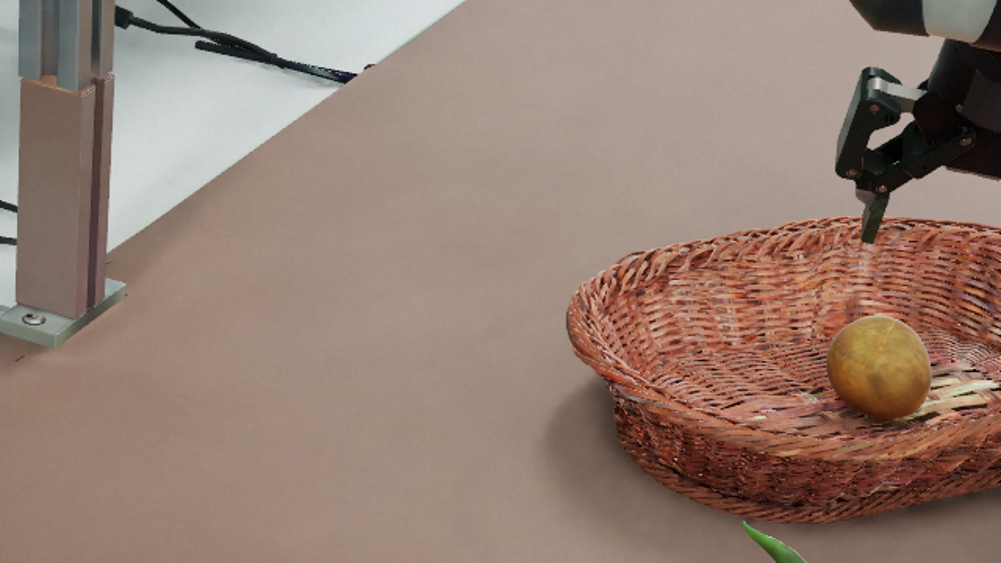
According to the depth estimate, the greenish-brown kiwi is 6 feet from the camera.
